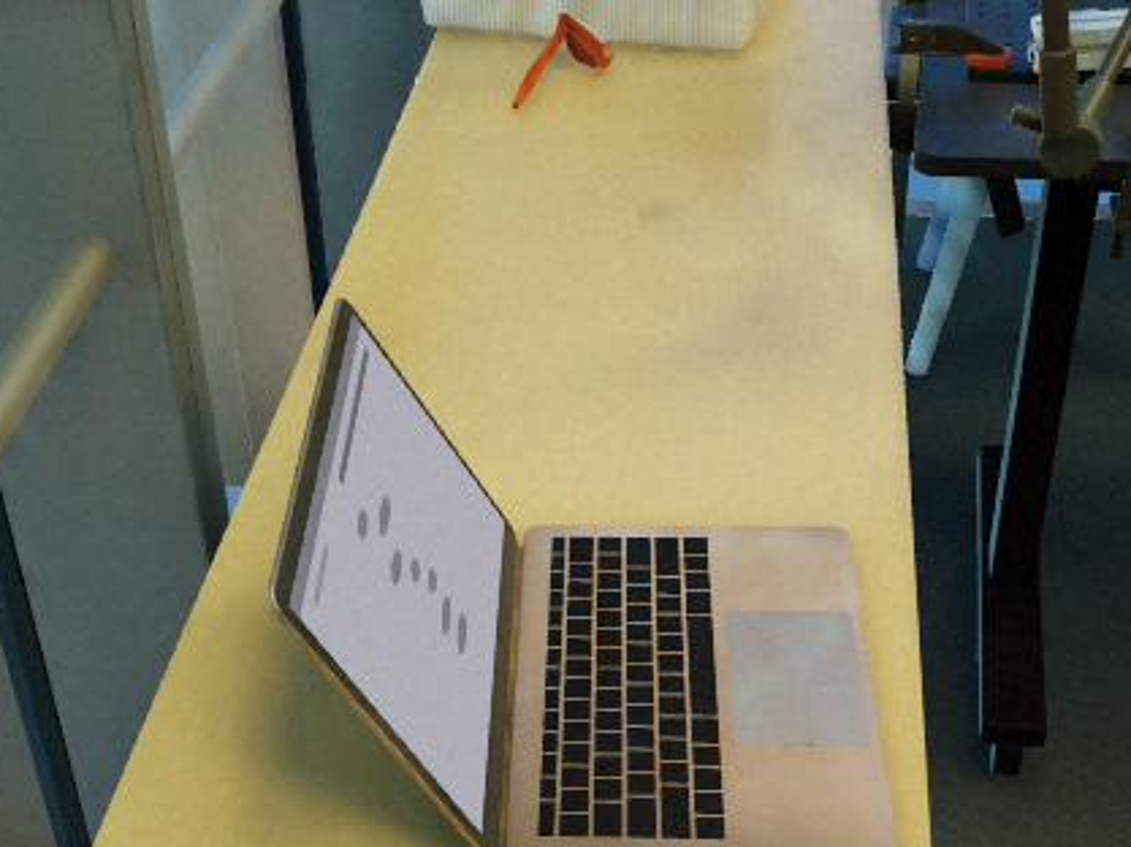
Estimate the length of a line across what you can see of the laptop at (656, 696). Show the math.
Actual span ≈ 21.3 cm
Endpoints: (513, 695), (875, 700)
Span in pixels = √((875 - 513)² + (700 - 695)²) = 362 px
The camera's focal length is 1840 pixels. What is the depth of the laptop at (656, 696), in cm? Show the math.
Distance = focal length · actual span / span in pixels = 1840 · 21.3 / 362 = 108.3 cm
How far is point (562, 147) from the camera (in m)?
1.705
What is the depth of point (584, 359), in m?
1.412
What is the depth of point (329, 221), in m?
2.336
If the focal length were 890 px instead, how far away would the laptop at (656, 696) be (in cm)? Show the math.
Distance = focal length · actual span / span in pixels = 890 · 21.3 / 362 = 52.4 cm
